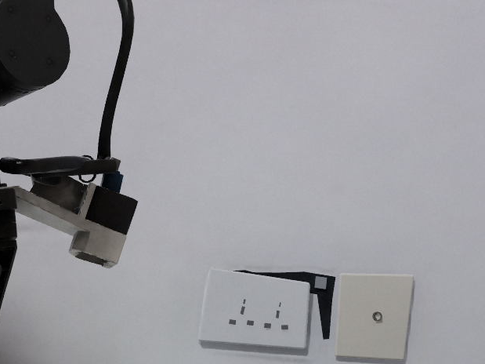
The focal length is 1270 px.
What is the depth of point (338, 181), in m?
1.35
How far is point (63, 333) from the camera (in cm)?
132.6
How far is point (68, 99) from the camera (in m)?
1.34
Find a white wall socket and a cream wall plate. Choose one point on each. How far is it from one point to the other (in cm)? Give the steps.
White wall socket: at (262, 304), depth ≈ 132.8 cm
Cream wall plate: at (373, 322), depth ≈ 133.6 cm
Difference in the image plane ≈ 11.9 cm
Depth difference = 133.6 - 132.8 = 0.8 cm
Distance = √(difference in the image plane² + depth difference²) = √(11.9² + 0.8²) = 11.9 cm
